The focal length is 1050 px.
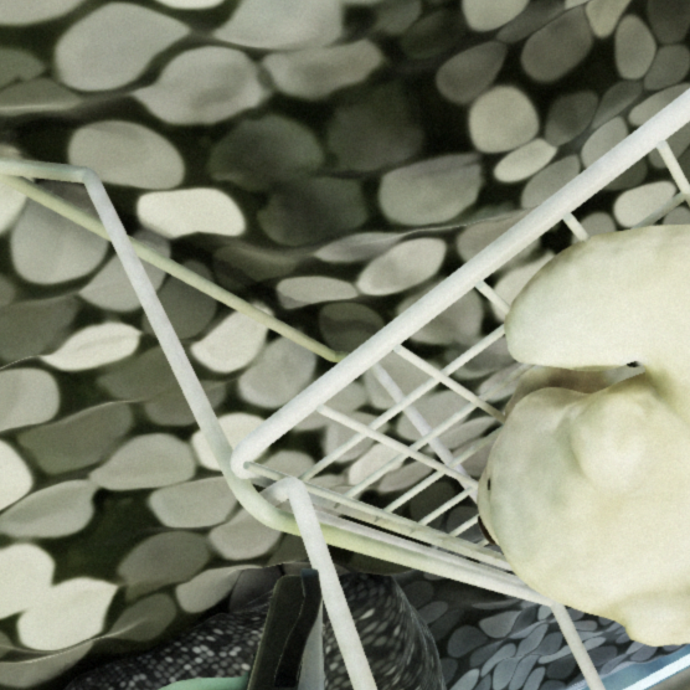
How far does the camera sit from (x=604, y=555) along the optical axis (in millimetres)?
271

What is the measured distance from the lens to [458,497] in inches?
14.71

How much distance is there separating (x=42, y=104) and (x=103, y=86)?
0.023 metres

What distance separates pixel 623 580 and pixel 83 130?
0.872 feet

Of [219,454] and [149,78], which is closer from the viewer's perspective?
[219,454]

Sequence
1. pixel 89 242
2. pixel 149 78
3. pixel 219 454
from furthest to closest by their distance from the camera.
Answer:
pixel 89 242
pixel 149 78
pixel 219 454

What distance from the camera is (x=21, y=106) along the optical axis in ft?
1.206

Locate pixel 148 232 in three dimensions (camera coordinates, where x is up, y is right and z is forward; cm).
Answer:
(4.8, -8.6, 47.0)

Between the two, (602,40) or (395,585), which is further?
(395,585)

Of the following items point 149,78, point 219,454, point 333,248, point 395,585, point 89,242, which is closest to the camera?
point 219,454

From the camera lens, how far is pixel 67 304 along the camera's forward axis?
465 mm

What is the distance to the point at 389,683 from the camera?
2.241 ft

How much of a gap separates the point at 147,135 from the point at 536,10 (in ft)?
0.513

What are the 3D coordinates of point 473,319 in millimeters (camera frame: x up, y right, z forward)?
(13, 70, 569)

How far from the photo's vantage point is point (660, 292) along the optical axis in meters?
0.261

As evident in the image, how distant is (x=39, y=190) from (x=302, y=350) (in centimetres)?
19.9

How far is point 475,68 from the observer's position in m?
0.442

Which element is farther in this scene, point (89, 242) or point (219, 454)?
point (89, 242)

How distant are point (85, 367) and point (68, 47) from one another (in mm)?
191

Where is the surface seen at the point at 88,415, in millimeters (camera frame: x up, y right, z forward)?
(-36, -130, 536)

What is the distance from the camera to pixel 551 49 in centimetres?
45.0

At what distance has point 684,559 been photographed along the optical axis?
0.901ft

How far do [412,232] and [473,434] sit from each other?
20.8 centimetres
